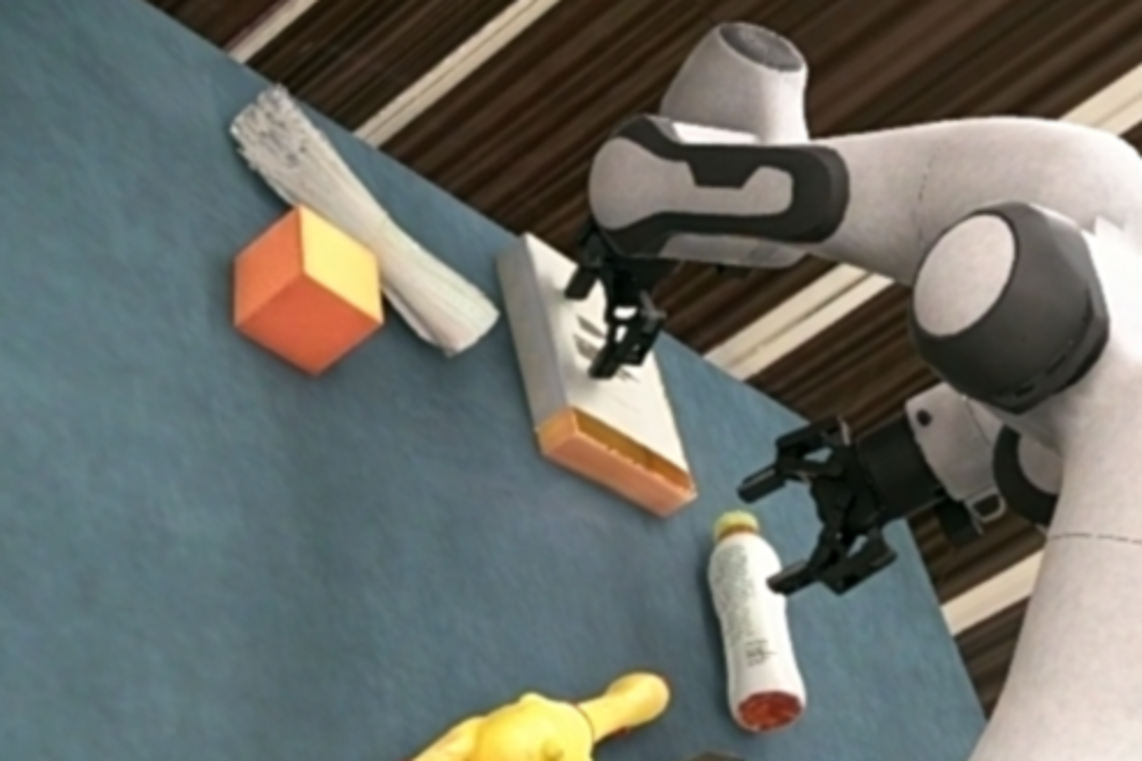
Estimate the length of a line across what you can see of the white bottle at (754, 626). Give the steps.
Real size ~ 5.6 cm
Edges: (722, 633), (784, 621)
Size in pixels = sqrt((784 - 722)**2 + (633 - 621)**2) = 63 px
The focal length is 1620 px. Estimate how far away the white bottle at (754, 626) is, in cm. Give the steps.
Depth = focal length * real size / size in pixels = 1620 * 5.6 / 63 = 144.0 cm
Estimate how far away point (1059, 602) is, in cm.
75.4
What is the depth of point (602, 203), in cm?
114.4
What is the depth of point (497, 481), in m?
1.277
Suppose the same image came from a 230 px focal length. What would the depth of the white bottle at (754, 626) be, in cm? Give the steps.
Depth = focal length * real size / size in pixels = 230 * 5.6 / 63 = 20.4 cm
